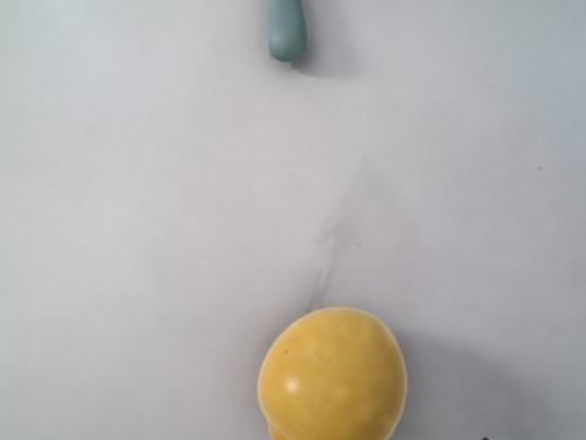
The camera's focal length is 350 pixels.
Depth-wise, the teal peeler @ (290, 23) exceeds the yellow lemon @ (315, 404) by 10.1 cm.
As far as I can tell, the point at (11, 160) is 19.0 cm from the camera.
Measured from the camera, the point at (252, 202) is 20.1 cm away.
The depth at the point at (130, 73) is 22.0 cm.
Depth comparison of the point at (85, 364) and the point at (509, 3): the farther is the point at (509, 3).
